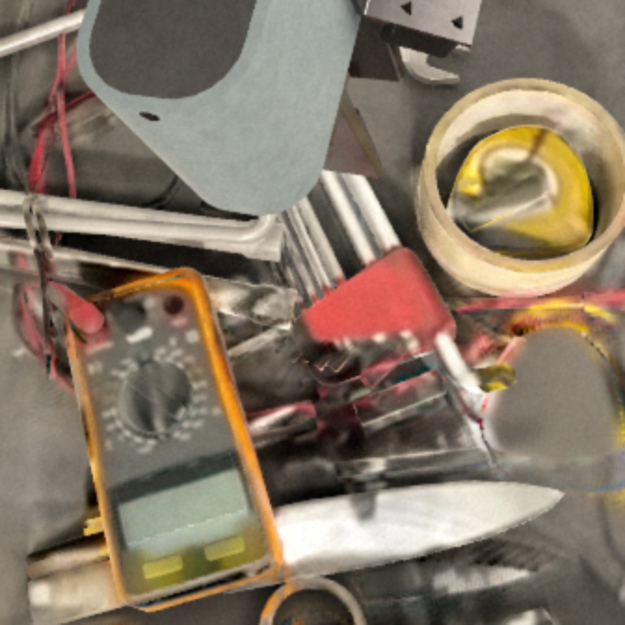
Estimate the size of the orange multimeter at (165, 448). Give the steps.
Physical size ≈ 14.3 cm
Edges: (120, 286), (206, 595)
Size in pixels = √((206 − 120)² + (595 − 286)²) = 321 px
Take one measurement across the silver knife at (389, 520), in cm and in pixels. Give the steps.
Physical size ≈ 3.1 cm
Edges: (384, 489), (397, 561)
Size in pixels = √((397 − 384)² + (561 − 489)²) = 73 px
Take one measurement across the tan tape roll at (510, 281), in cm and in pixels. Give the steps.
Physical size ≈ 9.9 cm
Edges: (441, 265), (600, 106)
Size in pixels = √((600 − 441)² + (265 − 106)²) = 225 px
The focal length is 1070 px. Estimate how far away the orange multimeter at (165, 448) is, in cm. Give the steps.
Distance from the camera = focal length × physical size / size in pixels = 1070 × 14.3 / 321 = 47.7 cm
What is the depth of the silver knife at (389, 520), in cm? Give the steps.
Distance from the camera = focal length × physical size / size in pixels = 1070 × 3.1 / 73 = 45.4 cm
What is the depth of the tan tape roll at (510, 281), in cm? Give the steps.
Distance from the camera = focal length × physical size / size in pixels = 1070 × 9.9 / 225 = 47.1 cm
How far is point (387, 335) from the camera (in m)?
0.482
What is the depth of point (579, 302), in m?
0.486
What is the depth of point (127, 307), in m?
0.496
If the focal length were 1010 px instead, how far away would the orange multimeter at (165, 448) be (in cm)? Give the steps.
Distance from the camera = focal length × physical size / size in pixels = 1010 × 14.3 / 321 = 45.0 cm
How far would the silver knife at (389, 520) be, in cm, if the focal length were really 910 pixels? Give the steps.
Distance from the camera = focal length × physical size / size in pixels = 910 × 3.1 / 73 = 38.6 cm
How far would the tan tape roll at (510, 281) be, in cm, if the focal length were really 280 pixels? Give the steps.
Distance from the camera = focal length × physical size / size in pixels = 280 × 9.9 / 225 = 12.3 cm
